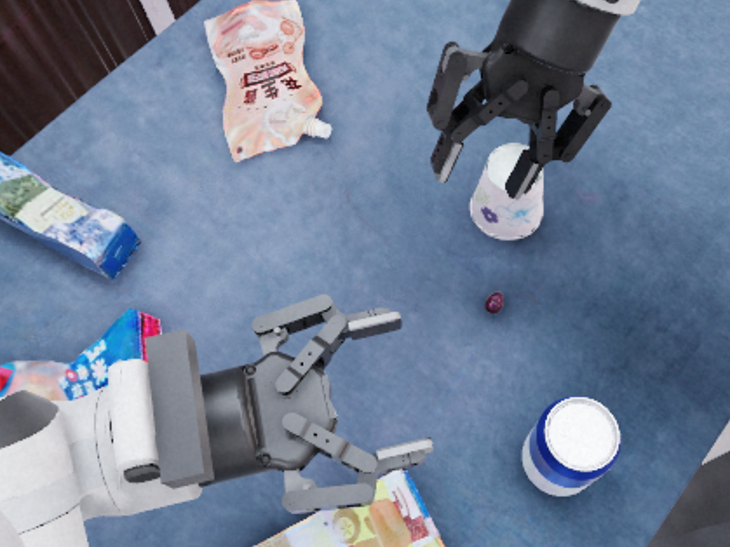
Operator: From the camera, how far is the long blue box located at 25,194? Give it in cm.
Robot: 76.3 cm.
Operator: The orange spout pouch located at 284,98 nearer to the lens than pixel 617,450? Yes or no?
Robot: No.
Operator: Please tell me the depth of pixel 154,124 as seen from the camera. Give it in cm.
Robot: 84.9 cm.
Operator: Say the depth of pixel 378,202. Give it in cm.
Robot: 79.2 cm.
